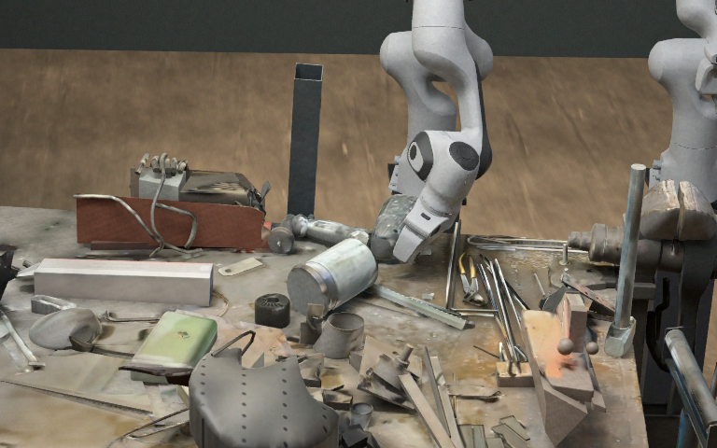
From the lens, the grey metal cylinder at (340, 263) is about 4.01 m away.
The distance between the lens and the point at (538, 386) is 3.67 m.
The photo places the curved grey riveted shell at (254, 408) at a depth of 3.41 m.
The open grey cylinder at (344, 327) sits 3.91 m from the camera.
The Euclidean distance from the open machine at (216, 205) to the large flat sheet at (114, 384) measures 0.62 m.
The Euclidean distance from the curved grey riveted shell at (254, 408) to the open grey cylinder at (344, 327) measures 0.53 m.
